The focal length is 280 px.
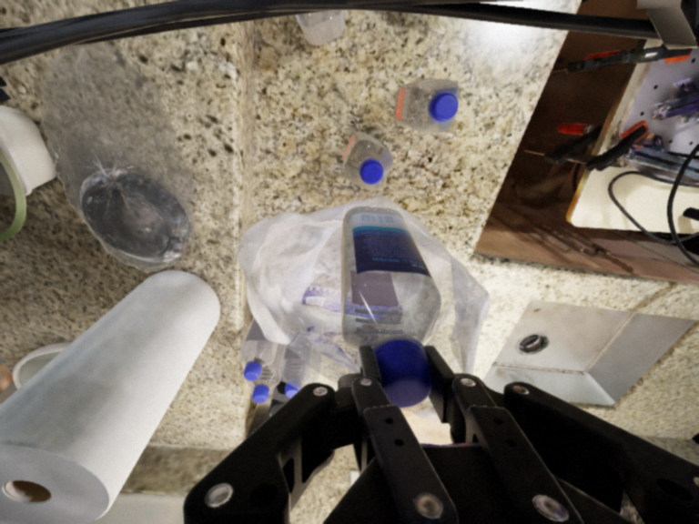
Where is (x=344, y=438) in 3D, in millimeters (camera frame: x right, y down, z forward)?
(-2, 68, 109)

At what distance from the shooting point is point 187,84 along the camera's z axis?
360mm

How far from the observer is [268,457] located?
77mm

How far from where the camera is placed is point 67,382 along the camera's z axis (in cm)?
28.6

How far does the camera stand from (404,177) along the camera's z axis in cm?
54.1

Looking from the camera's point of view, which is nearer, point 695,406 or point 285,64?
point 285,64

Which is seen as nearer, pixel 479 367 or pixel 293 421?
pixel 293 421

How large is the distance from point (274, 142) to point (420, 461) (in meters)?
0.53

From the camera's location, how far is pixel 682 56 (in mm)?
457

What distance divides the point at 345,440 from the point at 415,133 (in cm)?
50.8

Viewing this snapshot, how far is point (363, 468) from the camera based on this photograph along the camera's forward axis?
3.70 inches

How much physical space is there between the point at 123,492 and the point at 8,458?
60.1cm

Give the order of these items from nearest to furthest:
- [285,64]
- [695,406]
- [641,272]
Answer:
1. [285,64]
2. [641,272]
3. [695,406]

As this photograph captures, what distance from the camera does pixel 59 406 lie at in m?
0.27

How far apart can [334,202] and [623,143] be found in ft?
1.74

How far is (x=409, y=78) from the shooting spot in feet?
1.52

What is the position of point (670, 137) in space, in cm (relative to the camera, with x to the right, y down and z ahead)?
(58.7, -22.7, 51.8)
